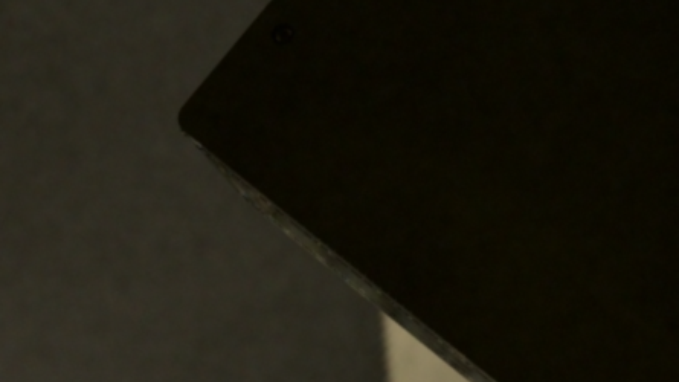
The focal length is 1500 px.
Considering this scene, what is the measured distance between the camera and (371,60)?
0.65 m

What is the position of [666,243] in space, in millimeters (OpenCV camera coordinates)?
(128, 21, 600)

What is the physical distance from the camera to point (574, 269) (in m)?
0.60

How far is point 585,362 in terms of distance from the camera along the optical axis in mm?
593

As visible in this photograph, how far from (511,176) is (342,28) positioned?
0.327 feet

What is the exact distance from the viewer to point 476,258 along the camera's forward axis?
0.61 metres

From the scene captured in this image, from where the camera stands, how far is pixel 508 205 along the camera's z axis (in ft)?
2.02

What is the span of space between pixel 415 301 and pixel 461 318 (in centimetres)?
2.0

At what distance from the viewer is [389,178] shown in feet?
2.07

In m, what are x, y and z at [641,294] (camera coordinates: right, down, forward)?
(0.118, 0.041, 0.596)

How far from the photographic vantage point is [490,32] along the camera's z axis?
63.9 cm

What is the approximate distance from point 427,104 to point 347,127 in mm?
35

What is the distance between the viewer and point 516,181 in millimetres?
619

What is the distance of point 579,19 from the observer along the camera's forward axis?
633 mm

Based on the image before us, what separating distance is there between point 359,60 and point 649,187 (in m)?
0.13

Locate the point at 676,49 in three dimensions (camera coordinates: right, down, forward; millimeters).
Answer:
(136, -57, 621)
